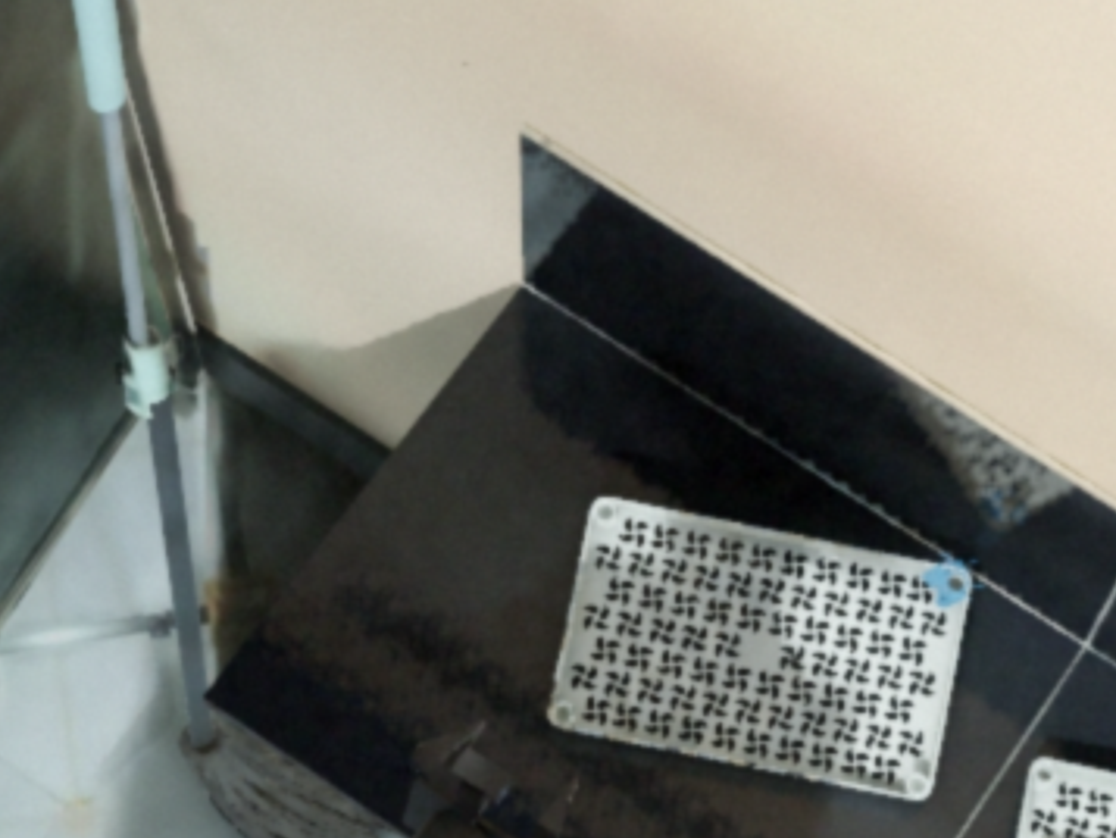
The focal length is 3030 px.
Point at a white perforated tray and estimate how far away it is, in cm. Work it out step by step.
Position in the image: (908, 780)
Edge pixels: (572, 605), (953, 681)
Apparent size = √((953 − 572)² + (681 − 605)²) = 389 px
Physical size ≈ 33.4 cm
Depth = focal length × physical size / apparent size = 3030 × 33.4 / 389 = 260.2 cm
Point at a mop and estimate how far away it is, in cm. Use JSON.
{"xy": [220, 755], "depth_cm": 330.2}
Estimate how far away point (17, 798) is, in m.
3.382
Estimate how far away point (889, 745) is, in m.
2.606
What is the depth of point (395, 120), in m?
2.617
